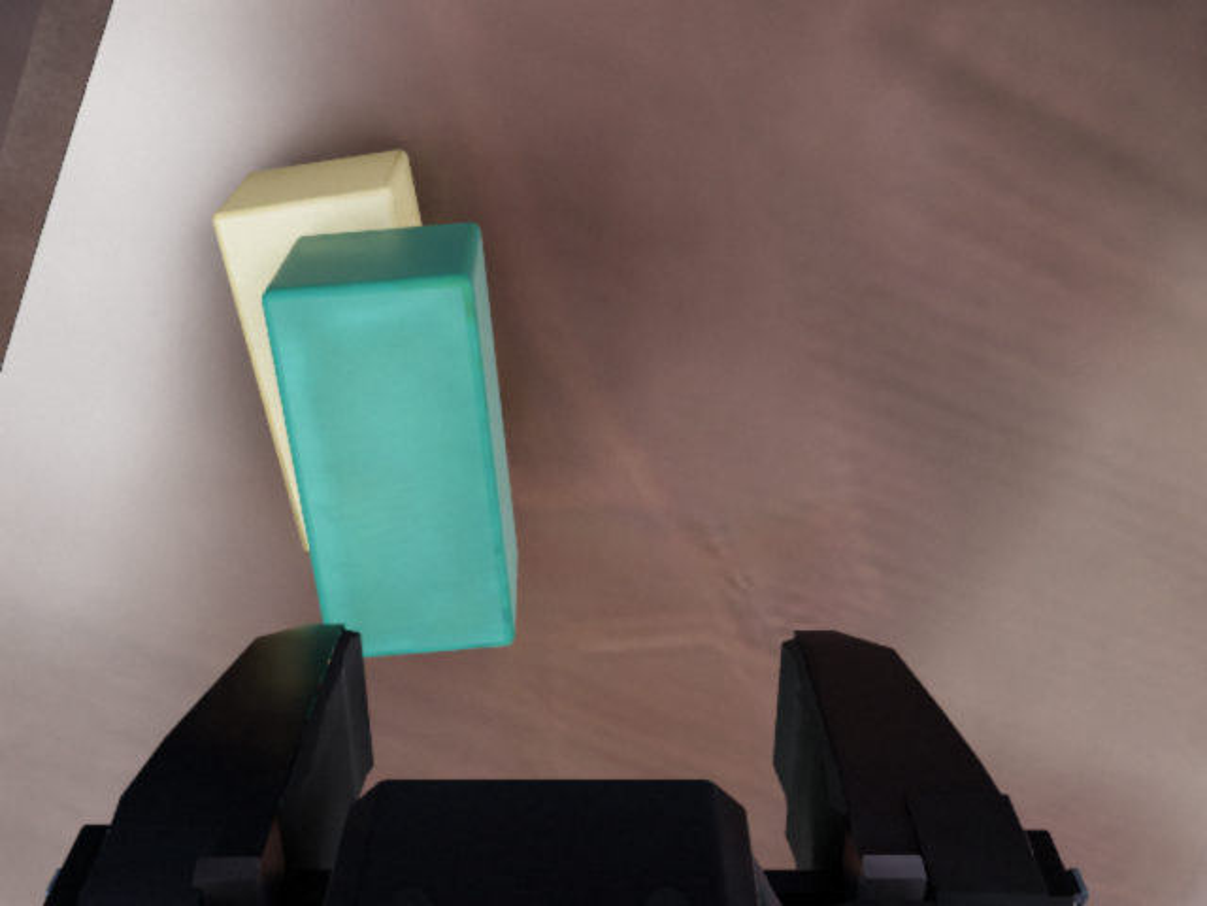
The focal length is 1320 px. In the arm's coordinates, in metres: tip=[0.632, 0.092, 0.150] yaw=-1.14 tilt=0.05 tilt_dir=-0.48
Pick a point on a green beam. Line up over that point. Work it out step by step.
Green beam: at (436, 448)
Where the gripper would land: (562, 391)
Offset right in the image ≈ -0.019 m
Offset up in the image ≈ 0.015 m, ignoring height (the point only appears below the landing spot because of the viewpoint)
Image right, in the arm's axes = (cos(yaw), sin(yaw)) = (cos(-1.14), sin(-1.14)) = (0.418, -0.909)
Image up, in the arm's axes = (-sin(yaw), cos(yaw)) = (0.909, 0.418)
Move = offset right × image right + offset up × image up = -0.019 × (0.418, -0.909) + 0.015 × (0.909, 0.418) = (0.006, 0.024) m
Target = tip + move = (0.632, 0.092) + (0.006, 0.024) = (0.638, 0.116) m
Distance to move = √(0.006² + 0.024²) = 0.025 m
Lined up to begin with (within 0.02 m)? 0.025 ≥ 0.02, so no
